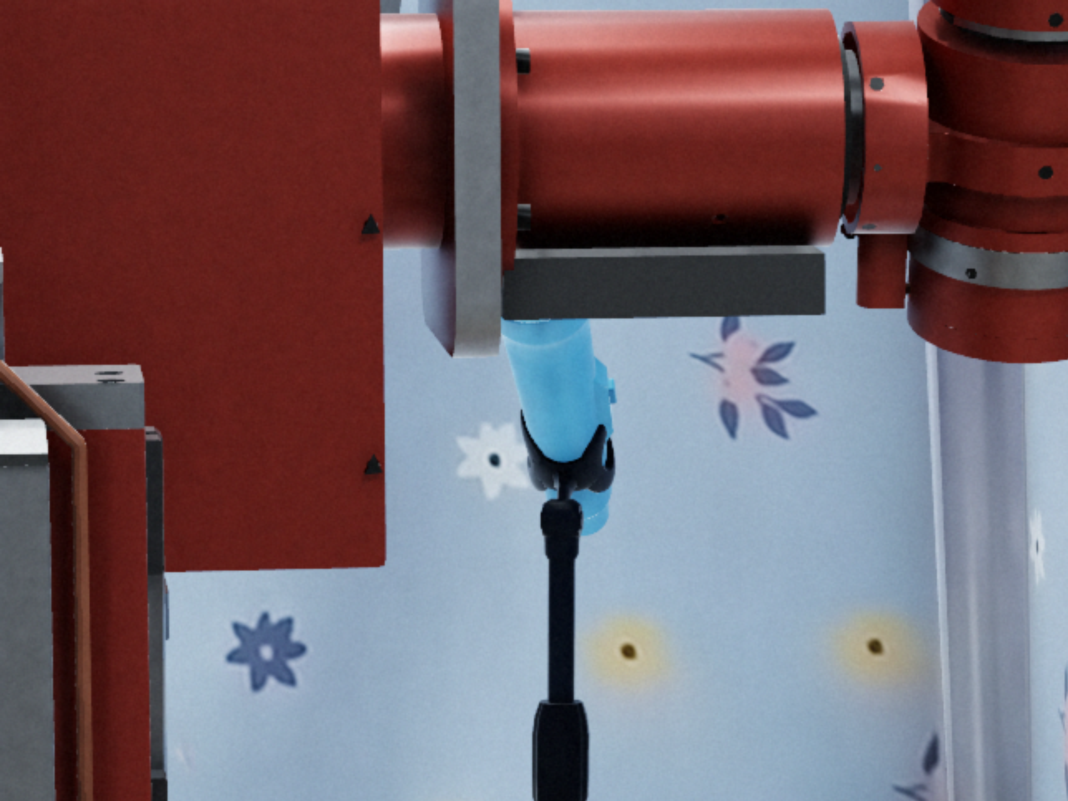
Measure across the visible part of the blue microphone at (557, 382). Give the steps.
Physical size ≈ 3.9 cm
Opposite edges: (517, 394), (606, 369)
Size in pixels = sqrt((606 - 517)^2 + (394 - 369)^2) = 92 px
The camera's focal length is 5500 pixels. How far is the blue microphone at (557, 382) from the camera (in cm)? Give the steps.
Distance from the camera = focal length * physical size / size in pixels = 5500 * 3.9 / 92 = 233.2 cm
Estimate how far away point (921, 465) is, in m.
2.664
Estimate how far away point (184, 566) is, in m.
1.792
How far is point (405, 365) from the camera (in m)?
2.612
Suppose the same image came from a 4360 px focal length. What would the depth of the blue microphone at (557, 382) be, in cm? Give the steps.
Distance from the camera = focal length * physical size / size in pixels = 4360 * 3.9 / 92 = 184.8 cm
